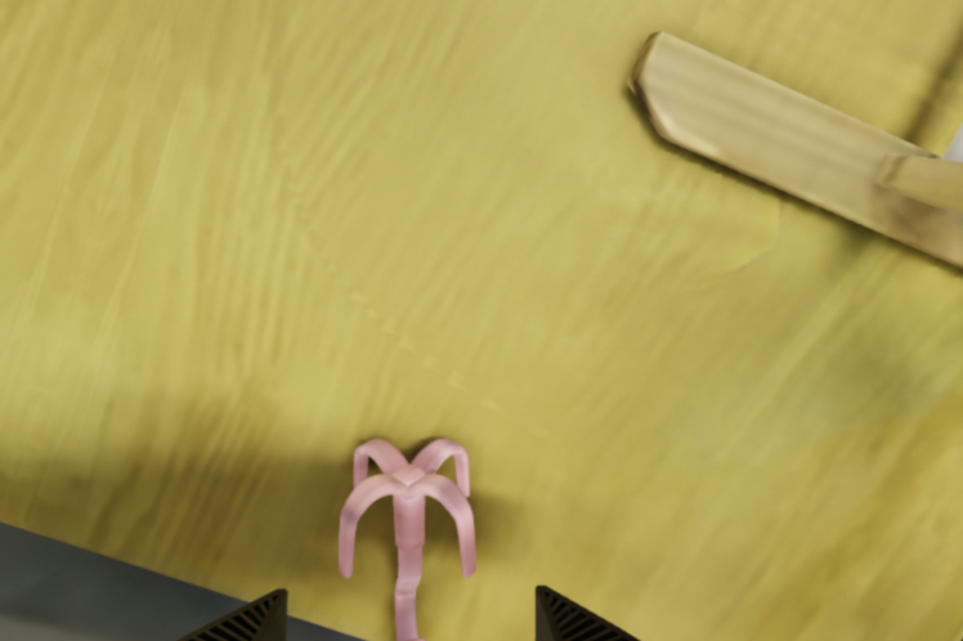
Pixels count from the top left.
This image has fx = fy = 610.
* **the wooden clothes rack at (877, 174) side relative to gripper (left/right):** right
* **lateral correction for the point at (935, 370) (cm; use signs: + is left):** -22.1
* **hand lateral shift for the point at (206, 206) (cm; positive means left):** 8.4
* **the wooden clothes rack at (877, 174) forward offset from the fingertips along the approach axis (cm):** 3.2
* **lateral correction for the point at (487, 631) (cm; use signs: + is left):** -3.3
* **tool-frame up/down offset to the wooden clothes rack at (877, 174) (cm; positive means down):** -14.1
